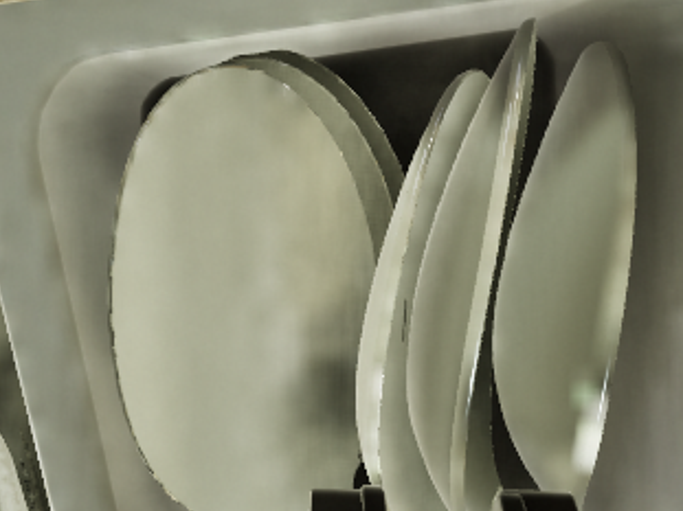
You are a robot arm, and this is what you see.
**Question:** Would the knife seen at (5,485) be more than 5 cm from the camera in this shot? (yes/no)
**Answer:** yes

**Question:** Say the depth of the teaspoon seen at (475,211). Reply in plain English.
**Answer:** Its depth is about 9.3 cm.

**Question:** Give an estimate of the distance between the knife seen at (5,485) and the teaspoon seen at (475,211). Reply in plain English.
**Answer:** Somewhere around 6.8 cm.

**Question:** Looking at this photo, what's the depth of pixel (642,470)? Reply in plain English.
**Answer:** 12.0 cm or so.

